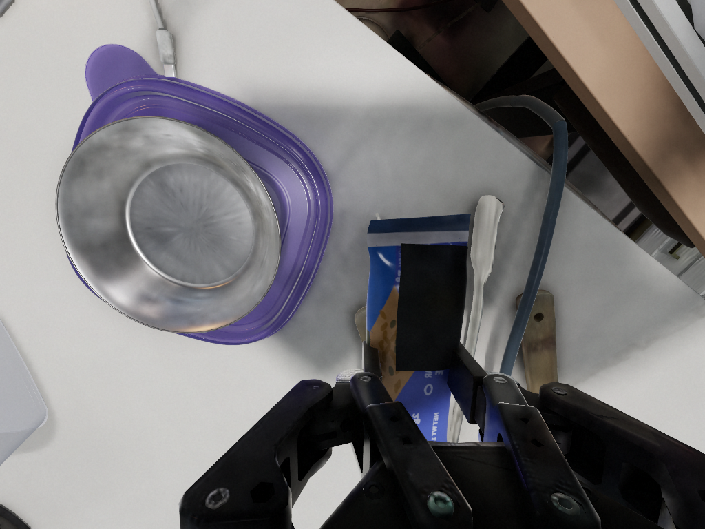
- How big a vertical shift, in the end effector's frame, aims the gripper at the silver dish at 118,213?
[a] down by 75 millimetres [b] up by 75 millimetres
- [b]
- To get my fingers lined up with the silver dish at 118,213, which way and how far do I move sideways?
[a] left by 187 millimetres [b] right by 187 millimetres
- [a]
- Tell me whether the jaws would still fall short of the silver dish at 118,213 once pushed 33 millimetres along their axis.
[a] No [b] Yes
- [b]
- What move in the plane at right angles to the fingers makes the tool tip face the charging cable at 162,36 head-on?
[a] right by 139 millimetres, up by 175 millimetres [b] left by 139 millimetres, up by 175 millimetres [c] right by 139 millimetres, down by 175 millimetres [d] left by 139 millimetres, down by 175 millimetres
- [b]
